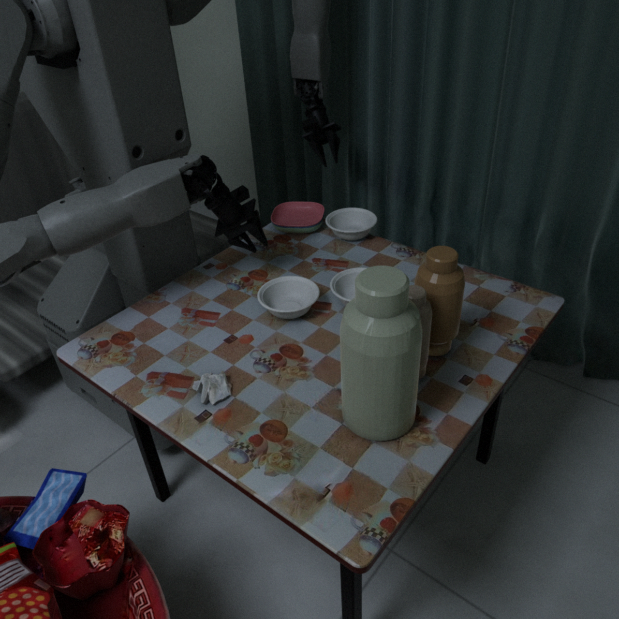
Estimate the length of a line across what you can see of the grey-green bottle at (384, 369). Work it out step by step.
Physical size ~ 12.5 cm
Edges: (340, 369), (419, 370)
Size in pixels = sqrt((419 - 340)**2 + (370 - 369)**2) = 79 px
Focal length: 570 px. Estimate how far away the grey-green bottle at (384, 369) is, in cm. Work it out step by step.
Distance = focal length * physical size / size in pixels = 570 * 12.5 / 79 = 90.2 cm
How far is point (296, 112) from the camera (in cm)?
201.9
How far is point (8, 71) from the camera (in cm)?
103.6
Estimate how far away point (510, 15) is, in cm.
144.4
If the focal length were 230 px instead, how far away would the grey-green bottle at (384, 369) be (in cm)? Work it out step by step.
Distance = focal length * physical size / size in pixels = 230 * 12.5 / 79 = 36.4 cm
